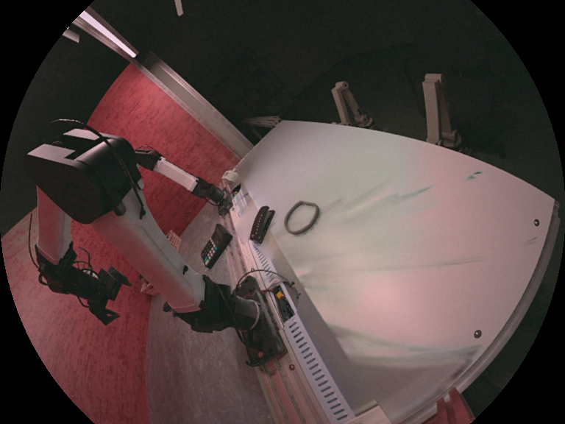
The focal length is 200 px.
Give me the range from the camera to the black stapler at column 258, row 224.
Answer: 50.5 centimetres
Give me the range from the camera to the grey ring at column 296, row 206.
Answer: 48.8 centimetres
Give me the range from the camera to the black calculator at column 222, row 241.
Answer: 61.5 centimetres
